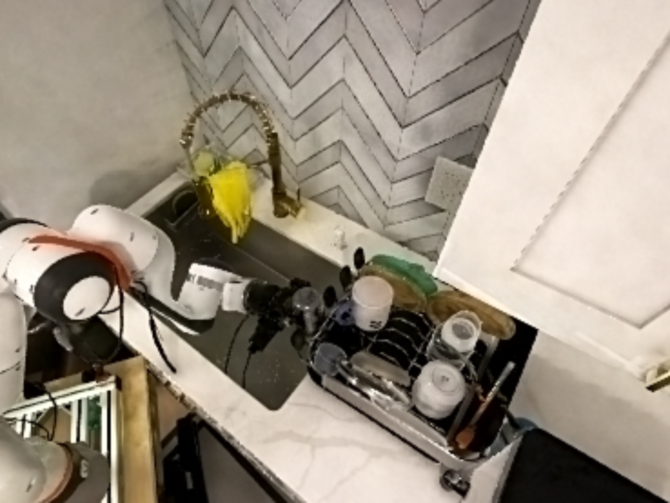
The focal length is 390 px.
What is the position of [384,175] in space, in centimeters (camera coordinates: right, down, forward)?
(10.5, -17.7, 95.2)

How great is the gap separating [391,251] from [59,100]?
90.1 cm

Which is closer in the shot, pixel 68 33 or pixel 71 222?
pixel 68 33

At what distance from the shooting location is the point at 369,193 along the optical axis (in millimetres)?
1021

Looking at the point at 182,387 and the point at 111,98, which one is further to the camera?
the point at 111,98

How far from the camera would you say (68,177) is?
0.948m

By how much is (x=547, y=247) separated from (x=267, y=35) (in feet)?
2.445

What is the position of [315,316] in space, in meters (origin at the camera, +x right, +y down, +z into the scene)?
(-0.048, 0.135, 0.773)

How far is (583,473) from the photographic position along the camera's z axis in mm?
521

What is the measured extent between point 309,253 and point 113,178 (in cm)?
61.1

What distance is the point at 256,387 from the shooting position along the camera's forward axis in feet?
3.443

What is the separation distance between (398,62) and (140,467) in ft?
3.478

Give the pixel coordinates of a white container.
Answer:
(367, 302)

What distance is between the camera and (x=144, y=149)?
1115mm

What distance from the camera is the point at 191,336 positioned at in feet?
3.726

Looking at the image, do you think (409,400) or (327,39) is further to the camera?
(327,39)

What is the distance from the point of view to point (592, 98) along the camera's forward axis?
0.325m

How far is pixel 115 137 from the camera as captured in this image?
101.8 centimetres
